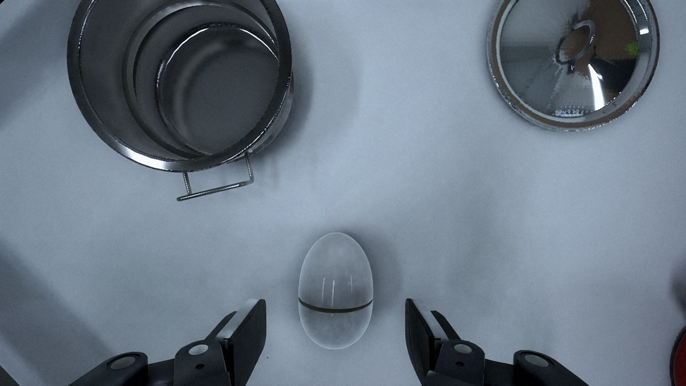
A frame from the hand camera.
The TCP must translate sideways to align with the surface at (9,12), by 0.165 m left.
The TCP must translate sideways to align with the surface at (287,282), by 0.030 m left.
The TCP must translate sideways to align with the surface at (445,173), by 0.065 m right.
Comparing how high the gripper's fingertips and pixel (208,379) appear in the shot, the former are higher.
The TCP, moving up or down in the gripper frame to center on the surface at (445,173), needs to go 0.068 m up.
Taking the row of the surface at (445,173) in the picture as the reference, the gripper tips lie below it.
